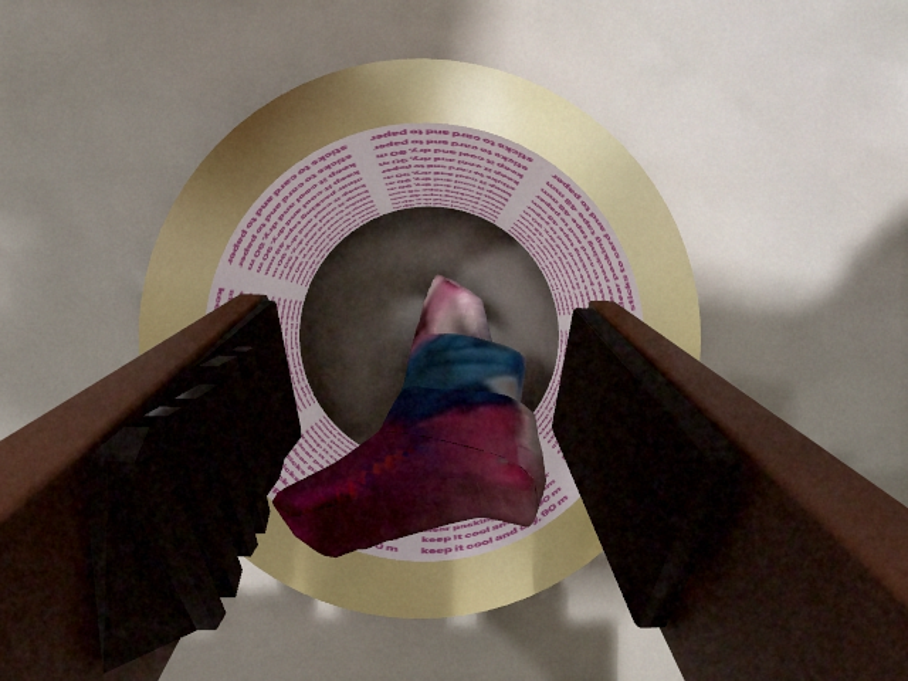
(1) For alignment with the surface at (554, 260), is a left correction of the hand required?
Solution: No
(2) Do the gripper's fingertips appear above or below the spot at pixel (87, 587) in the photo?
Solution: Above
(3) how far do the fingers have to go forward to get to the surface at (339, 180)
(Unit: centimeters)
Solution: 3.4 cm
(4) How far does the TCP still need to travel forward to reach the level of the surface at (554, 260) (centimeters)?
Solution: 4.7 cm
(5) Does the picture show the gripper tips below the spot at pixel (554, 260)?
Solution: Yes
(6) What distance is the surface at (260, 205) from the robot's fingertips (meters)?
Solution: 0.044 m
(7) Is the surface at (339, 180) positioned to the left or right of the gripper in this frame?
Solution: Left
